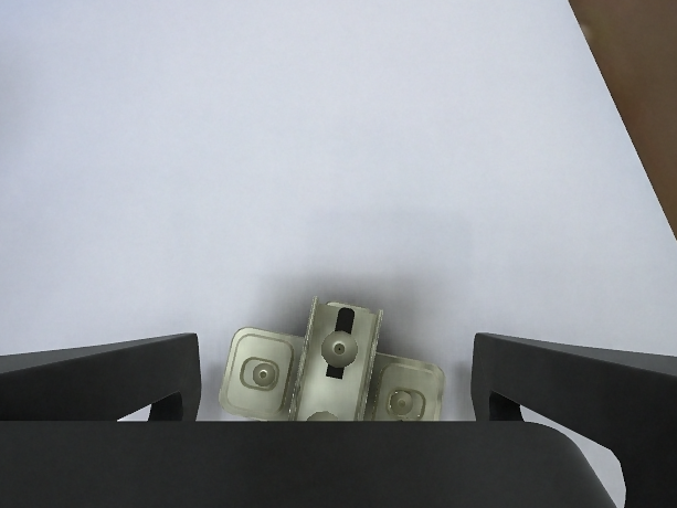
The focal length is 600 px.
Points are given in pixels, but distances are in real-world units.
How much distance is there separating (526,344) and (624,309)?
72mm

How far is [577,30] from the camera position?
0.164 meters

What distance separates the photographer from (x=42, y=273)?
0.502ft

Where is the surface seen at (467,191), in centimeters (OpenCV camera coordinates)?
(3.4, -1.6, 15.6)

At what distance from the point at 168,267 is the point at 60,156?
4.3cm

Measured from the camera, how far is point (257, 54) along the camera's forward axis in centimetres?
16.4

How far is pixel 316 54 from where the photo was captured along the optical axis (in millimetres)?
163

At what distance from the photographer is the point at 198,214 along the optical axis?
0.155 metres

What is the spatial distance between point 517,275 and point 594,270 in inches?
0.78

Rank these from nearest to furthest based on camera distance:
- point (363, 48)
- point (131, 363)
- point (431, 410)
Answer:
point (131, 363) → point (431, 410) → point (363, 48)

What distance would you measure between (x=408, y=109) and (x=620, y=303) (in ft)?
0.242

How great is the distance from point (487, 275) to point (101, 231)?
3.95 inches

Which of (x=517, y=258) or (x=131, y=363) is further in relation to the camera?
(x=517, y=258)

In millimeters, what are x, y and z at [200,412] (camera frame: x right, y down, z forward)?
(-34, 39, 146)

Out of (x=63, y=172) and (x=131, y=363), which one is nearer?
(x=131, y=363)

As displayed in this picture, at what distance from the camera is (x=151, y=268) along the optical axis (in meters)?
0.153

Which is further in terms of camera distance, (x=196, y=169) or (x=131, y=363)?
(x=196, y=169)

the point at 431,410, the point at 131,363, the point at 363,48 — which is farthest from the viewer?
the point at 363,48

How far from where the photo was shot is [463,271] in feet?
0.499

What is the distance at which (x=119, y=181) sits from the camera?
0.516 ft

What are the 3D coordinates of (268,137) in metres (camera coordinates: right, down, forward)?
(-0.019, -0.031, 0.159)

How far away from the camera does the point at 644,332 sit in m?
0.149
